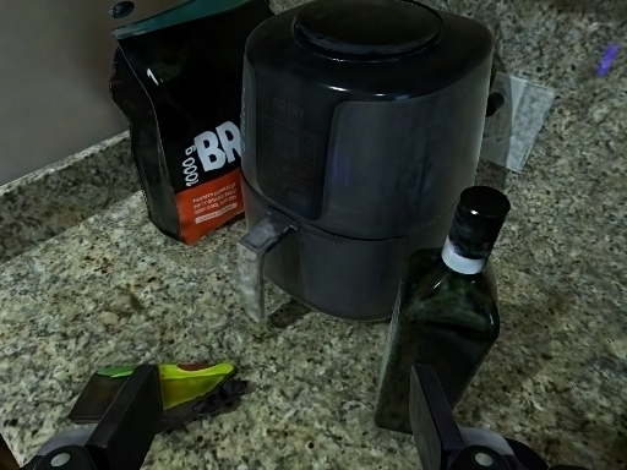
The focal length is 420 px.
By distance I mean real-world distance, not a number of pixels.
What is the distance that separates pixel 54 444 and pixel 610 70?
1.727ft

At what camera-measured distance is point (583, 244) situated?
0.537 m

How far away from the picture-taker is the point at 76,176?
2.134 ft

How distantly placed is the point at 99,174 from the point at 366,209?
1.595 ft

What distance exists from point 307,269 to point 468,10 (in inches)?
13.77

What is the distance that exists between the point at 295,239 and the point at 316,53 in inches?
7.68

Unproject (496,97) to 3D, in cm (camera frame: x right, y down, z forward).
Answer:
(21.4, -16.1, 49.1)

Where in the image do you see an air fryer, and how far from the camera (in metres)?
[360, 276], 0.466 metres

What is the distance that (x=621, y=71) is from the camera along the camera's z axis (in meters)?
0.414

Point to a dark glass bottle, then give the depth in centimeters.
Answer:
(464, 324), 30.0 centimeters

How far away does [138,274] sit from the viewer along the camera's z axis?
616 millimetres

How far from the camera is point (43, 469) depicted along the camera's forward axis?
9.6 cm

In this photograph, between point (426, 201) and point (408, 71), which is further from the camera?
point (426, 201)

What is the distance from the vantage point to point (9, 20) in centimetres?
51.2

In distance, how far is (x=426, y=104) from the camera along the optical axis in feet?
1.166

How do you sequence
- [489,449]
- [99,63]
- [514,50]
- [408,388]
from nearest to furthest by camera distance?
1. [489,449]
2. [408,388]
3. [514,50]
4. [99,63]

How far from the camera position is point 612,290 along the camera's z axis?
54.4cm

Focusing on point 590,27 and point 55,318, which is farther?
point 55,318

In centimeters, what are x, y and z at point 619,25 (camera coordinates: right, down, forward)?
(28.8, -19.8, 39.6)
